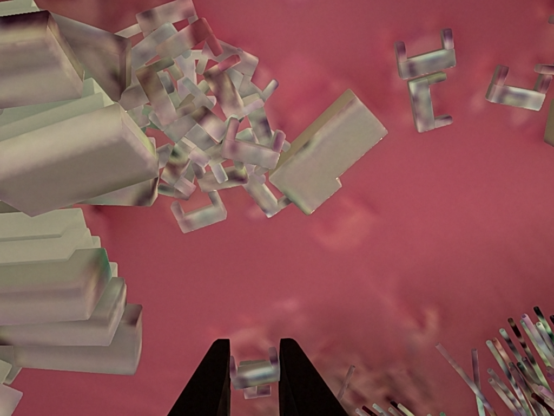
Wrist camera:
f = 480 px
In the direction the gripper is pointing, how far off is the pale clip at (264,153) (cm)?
0.8 cm.
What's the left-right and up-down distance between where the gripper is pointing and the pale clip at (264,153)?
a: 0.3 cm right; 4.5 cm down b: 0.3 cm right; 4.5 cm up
b: 0.3 cm right; 4.5 cm up
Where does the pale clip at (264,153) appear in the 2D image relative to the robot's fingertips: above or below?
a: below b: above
b: above
